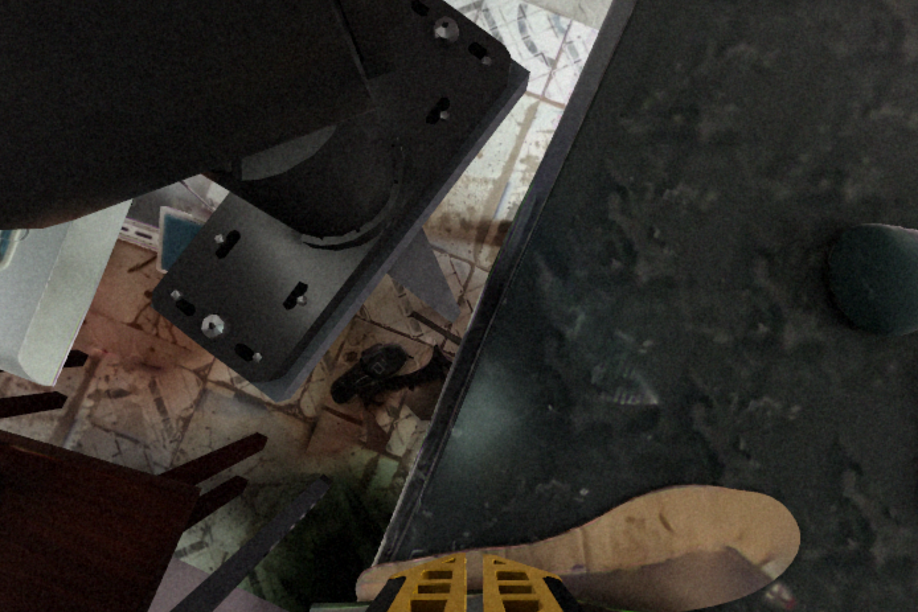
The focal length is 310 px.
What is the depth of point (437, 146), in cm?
14.9
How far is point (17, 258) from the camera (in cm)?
26.2
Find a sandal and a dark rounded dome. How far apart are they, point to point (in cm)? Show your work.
Sandal: at (380, 364), depth: about 90.9 cm
Dark rounded dome: at (888, 280), depth: about 15.9 cm
Gap in the image plane: about 49.4 cm
Depth gap = 90.9 - 15.9 = 75.0 cm
Distance = sqrt(gap in the image plane^2 + depth gap^2) = sqrt(49.4^2 + 75.0^2) = 89.8 cm
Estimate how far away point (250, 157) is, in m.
0.09
